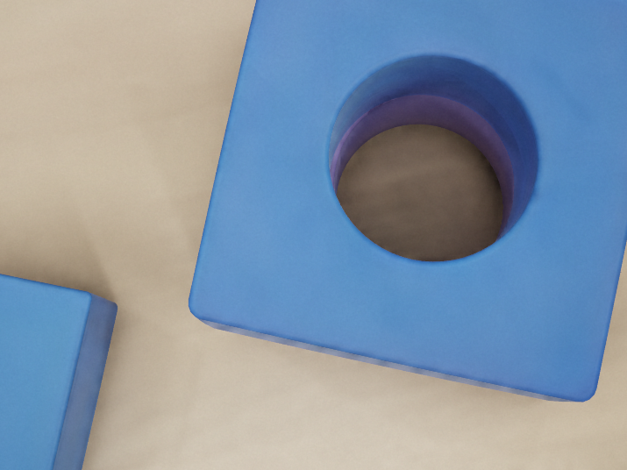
> How far is the blue block at x=308, y=94 from where the picture was taken (cm)? Roughly is fine. Write numbers in words.
twenty-seven centimetres
> Which is farther out, the point at x=359, y=431 or the point at x=202, y=261?
the point at x=359, y=431
> Find the depth of the point at x=340, y=27. Report lengths in cm. Roughly is fine. Write numbers in words.
twenty-seven centimetres
> distance from camera to the point at x=333, y=258 (cm)? Roughly is fine. Write numbers in words.
twenty-seven centimetres
> Let me know the depth of the point at x=242, y=119. Report lengths in cm. Roughly is fine. Write numbers in words.
twenty-seven centimetres
> Next, the distance between the blue block at x=308, y=94 and the point at x=333, y=258. Report lengths in cm. Roughly is fine. Write numbers in words.
three centimetres
> Find the distance between the point at x=202, y=261 and the point at x=340, y=27. Report lengths in cm. Roughly is fine. Write numbers in words.
five centimetres
> Range to the point at x=352, y=263 (cm)? Roughly is fine. Write numbers in words.
twenty-seven centimetres
